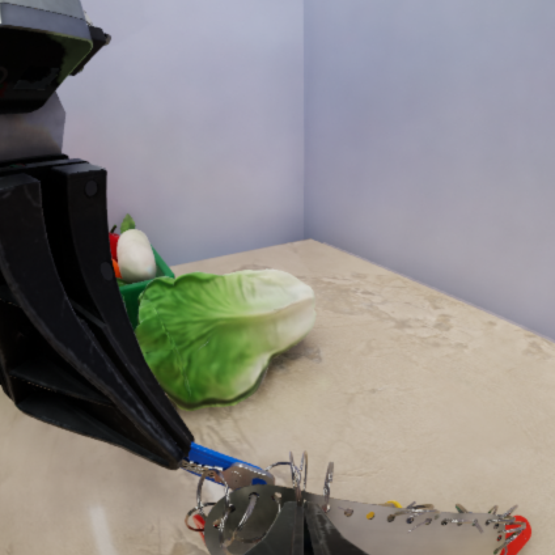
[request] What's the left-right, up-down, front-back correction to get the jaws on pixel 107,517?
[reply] 12.5 cm left, 10.1 cm down, 2.9 cm forward
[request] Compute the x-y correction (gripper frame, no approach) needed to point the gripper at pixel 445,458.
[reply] 11.0 cm right, 9.5 cm down
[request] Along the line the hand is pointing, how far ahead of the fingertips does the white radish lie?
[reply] 31.0 cm
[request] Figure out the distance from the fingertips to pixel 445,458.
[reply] 16.8 cm
